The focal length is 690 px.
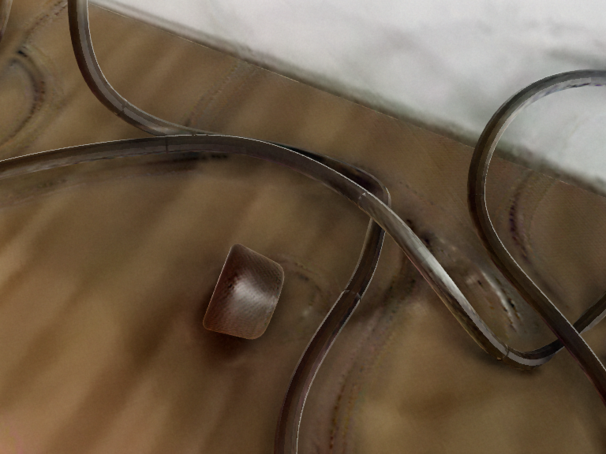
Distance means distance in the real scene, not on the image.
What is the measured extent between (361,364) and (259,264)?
0.043 meters

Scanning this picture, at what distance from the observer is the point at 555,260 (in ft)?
0.778

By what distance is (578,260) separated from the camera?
0.239m

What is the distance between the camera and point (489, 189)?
0.252 m

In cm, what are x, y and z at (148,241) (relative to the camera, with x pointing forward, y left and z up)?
(21.5, 4.8, -0.5)

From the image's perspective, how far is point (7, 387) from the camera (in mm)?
180

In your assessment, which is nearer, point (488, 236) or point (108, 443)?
point (108, 443)

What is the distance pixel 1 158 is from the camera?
0.737 feet

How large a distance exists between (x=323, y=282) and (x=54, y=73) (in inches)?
4.97

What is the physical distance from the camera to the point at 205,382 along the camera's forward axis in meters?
0.190

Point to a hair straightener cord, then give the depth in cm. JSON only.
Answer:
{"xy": [363, 183], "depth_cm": 23.1}

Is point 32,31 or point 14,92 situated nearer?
point 14,92

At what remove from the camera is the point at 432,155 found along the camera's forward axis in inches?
10.17

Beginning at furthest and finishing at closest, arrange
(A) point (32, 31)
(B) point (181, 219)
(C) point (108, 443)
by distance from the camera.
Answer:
(A) point (32, 31) > (B) point (181, 219) > (C) point (108, 443)

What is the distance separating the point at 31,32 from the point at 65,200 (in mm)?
84

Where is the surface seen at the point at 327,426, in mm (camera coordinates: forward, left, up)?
(188, -7, -54)

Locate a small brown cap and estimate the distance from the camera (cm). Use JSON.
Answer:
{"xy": [237, 284], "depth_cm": 18.2}

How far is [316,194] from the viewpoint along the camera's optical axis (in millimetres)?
237

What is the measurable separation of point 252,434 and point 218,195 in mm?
82
